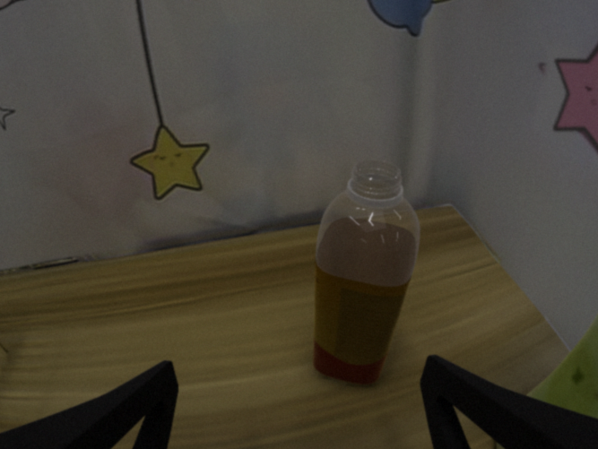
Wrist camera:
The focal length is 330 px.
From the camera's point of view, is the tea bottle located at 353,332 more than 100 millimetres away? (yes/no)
Yes.
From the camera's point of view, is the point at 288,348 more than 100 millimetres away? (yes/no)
Yes.
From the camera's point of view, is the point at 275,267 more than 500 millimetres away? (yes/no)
No.
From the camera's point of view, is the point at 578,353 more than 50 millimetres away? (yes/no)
Yes.
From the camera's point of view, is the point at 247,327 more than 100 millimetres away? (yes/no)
Yes.
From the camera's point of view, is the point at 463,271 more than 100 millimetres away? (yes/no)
Yes.
